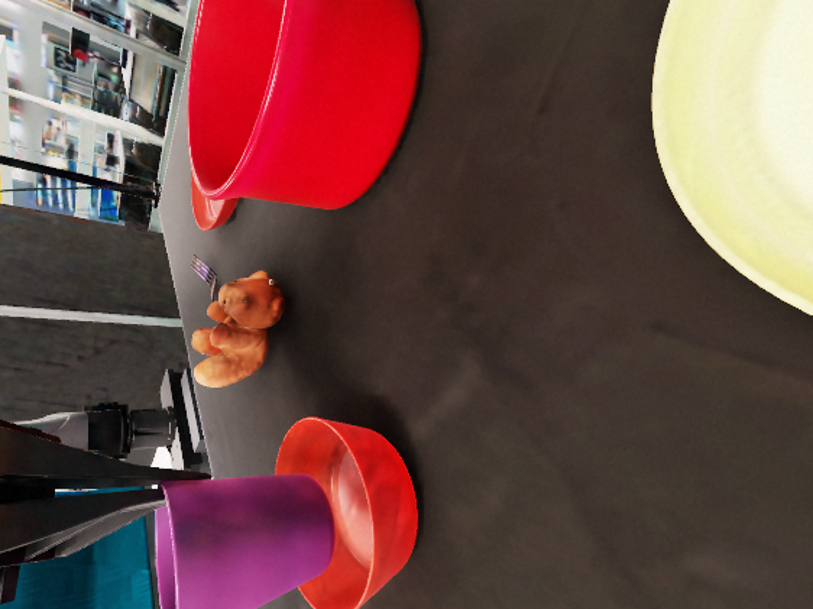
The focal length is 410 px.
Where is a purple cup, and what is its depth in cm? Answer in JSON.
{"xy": [229, 541], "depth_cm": 18.4}
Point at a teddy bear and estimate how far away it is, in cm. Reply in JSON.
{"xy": [243, 304], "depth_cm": 36.5}
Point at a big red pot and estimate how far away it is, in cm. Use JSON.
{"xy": [305, 103], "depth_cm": 20.9}
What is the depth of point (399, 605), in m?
0.256
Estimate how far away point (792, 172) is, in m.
0.121
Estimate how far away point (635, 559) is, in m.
0.154
